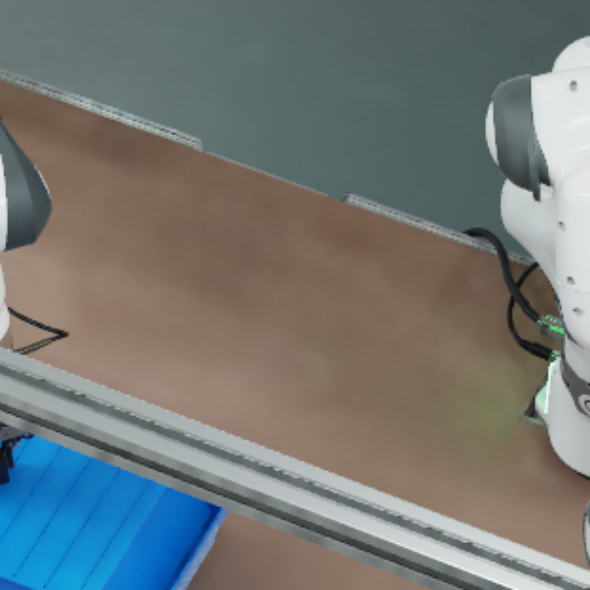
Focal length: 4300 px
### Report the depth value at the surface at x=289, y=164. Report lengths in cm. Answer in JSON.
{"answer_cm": 598}

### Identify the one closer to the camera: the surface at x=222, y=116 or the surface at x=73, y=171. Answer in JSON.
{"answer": "surface at x=73, y=171"}

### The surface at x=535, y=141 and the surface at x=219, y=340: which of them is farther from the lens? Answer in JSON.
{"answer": "surface at x=219, y=340"}

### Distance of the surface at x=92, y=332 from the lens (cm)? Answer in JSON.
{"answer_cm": 482}

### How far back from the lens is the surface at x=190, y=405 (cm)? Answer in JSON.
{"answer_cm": 475}

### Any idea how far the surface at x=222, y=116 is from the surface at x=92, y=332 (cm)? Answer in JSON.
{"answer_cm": 126}

